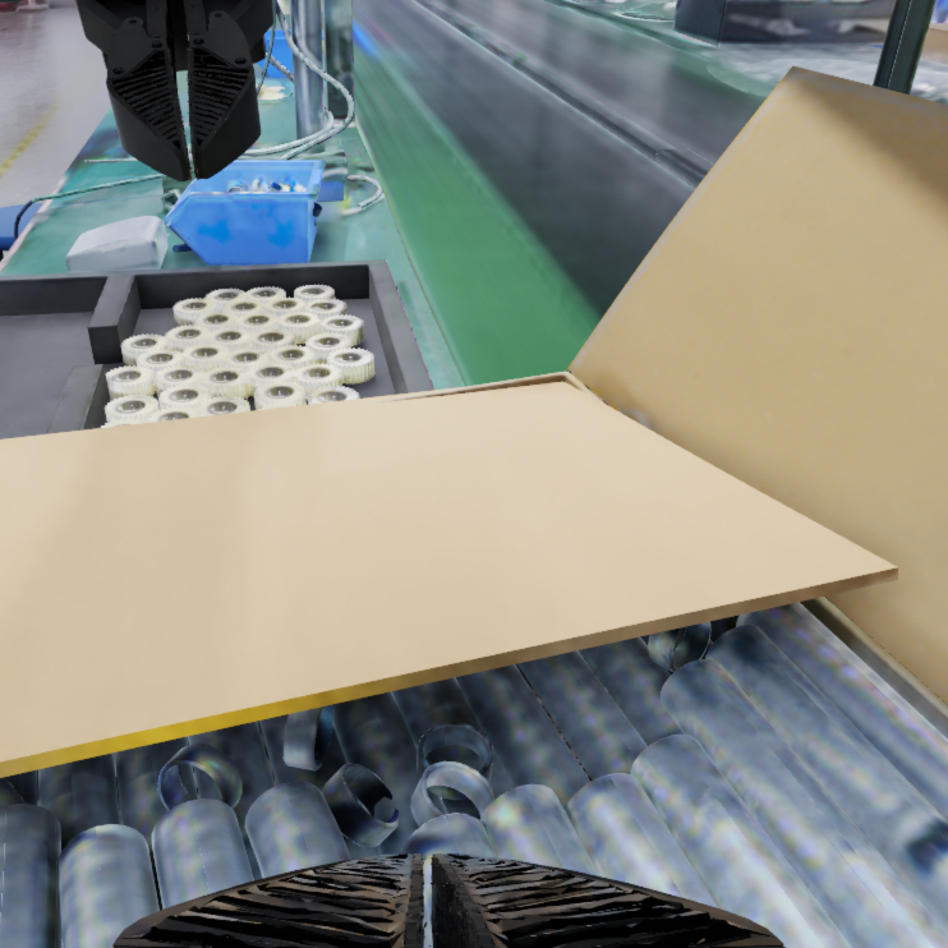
### The silver ring @ (214, 759), the spot at (723, 326): which is nearer to the fingertips?
The silver ring @ (214, 759).

### How would the gripper need to translate, in its own coordinates, for its tips to touch the spot at (855, 898)? Give it in cm.
Right: 8.5 cm, then down: 2.0 cm, then forward: 5.1 cm.

